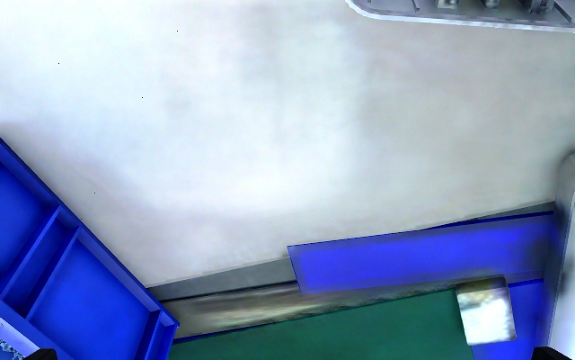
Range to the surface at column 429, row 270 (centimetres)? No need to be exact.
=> 28 centimetres
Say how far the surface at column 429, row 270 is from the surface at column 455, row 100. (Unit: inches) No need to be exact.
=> 4 inches
